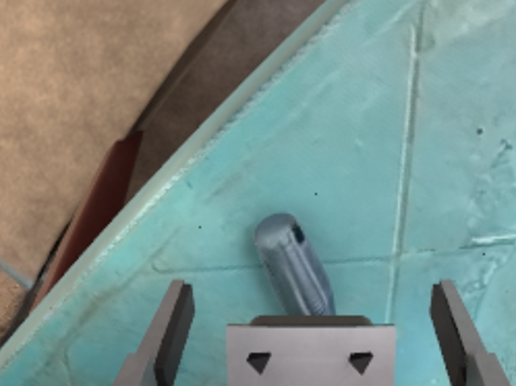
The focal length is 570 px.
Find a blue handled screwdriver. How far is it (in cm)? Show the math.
Location: (282, 237)
Opposite edges: (269, 281), (318, 256)
Span in the image = √((318 − 269)² + (281 − 256)²) = 55 px
Real span ≈ 2.5 cm
Distance = focal length × real span / span in the image = 570 × 2.5 / 55 = 25.9 cm
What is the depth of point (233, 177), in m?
0.260
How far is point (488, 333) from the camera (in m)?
0.319
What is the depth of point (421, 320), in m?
0.308
